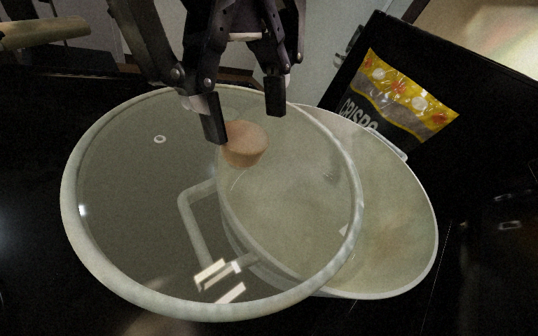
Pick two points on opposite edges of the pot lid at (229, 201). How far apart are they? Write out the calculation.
Real span ≈ 22.2 cm
Endpoints: (60, 214), (362, 192)
Span in the image = sqrt((362 - 60)^2 + (214 - 192)^2) = 303 px
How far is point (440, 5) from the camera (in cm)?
78.4
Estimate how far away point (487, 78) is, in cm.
32.8
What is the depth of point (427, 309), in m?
0.168
